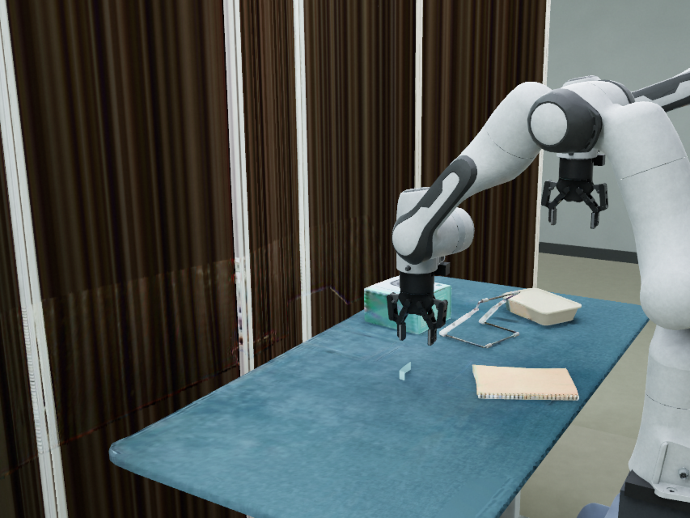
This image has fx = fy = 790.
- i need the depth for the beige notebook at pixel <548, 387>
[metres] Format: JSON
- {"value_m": 1.73}
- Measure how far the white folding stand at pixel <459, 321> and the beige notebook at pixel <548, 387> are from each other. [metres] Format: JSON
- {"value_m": 0.35}
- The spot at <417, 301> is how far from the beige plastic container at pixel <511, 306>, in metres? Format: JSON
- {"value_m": 0.59}
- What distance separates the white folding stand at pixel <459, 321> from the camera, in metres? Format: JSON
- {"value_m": 2.02}
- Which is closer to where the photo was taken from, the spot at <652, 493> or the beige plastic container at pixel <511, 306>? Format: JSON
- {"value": "spot at <652, 493>"}
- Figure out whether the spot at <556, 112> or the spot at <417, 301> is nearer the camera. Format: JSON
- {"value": "spot at <556, 112>"}
